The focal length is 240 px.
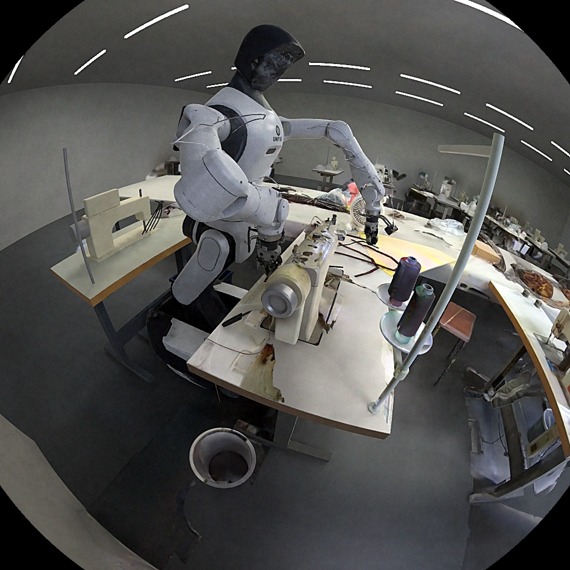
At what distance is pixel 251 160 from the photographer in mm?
675

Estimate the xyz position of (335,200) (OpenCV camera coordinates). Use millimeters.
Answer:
(460, -762, 2048)

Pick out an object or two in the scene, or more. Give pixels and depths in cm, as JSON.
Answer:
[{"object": "brown stool", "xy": [464, 322], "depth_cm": 119.8}, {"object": "white thread stand", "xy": [422, 342], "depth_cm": 35.6}, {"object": "sewing machine handwheel", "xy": [283, 295], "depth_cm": 50.6}, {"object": "flat brown carton", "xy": [480, 248], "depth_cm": 150.6}, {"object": "cream sewing machine", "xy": [298, 269], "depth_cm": 56.6}, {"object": "waste bucket", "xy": [224, 451], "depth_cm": 92.4}]

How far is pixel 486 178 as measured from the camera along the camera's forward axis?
206mm

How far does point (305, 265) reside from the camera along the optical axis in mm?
590

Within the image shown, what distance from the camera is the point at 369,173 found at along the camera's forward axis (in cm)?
89.4

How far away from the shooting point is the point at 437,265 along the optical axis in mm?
1220

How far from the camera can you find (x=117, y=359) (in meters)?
1.242

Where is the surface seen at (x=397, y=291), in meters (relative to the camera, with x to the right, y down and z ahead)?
(0.274, 0.017, 0.542)

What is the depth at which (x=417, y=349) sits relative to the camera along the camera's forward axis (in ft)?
1.203

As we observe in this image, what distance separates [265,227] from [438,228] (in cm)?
201.7

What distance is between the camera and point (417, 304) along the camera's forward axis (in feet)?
1.324

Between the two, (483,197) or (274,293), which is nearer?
(483,197)

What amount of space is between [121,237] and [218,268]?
2.432 feet

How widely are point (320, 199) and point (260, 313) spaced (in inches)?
62.90

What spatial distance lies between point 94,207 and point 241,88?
83.4 centimetres

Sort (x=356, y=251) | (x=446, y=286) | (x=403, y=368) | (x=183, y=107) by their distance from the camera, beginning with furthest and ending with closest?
(x=356, y=251) → (x=183, y=107) → (x=403, y=368) → (x=446, y=286)

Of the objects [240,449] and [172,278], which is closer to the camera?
[240,449]
